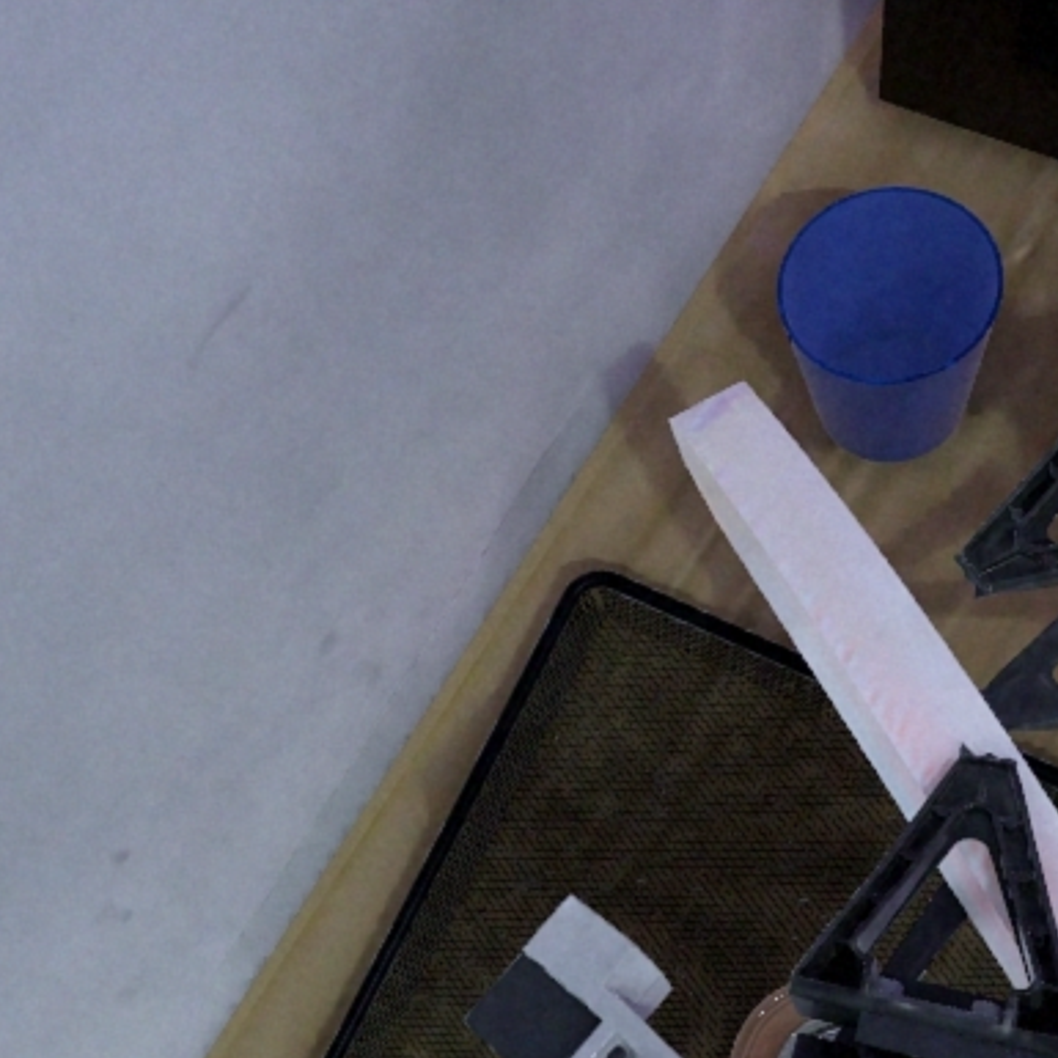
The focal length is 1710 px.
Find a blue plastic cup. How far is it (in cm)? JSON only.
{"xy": [872, 298], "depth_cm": 67.5}
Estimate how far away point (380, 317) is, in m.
0.527
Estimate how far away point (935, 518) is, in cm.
67.6
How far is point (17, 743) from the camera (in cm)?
47.9
